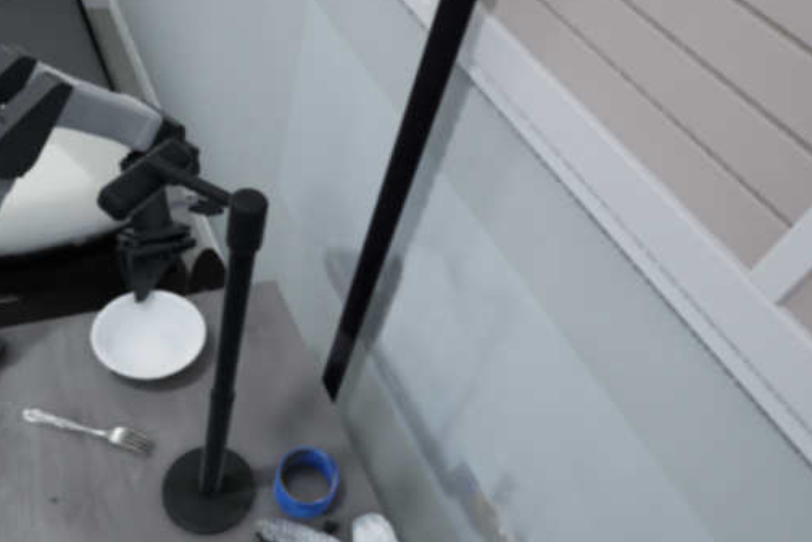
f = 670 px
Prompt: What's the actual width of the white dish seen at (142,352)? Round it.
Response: roughly 16 cm

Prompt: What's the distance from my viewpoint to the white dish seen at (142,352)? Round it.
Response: roughly 99 cm

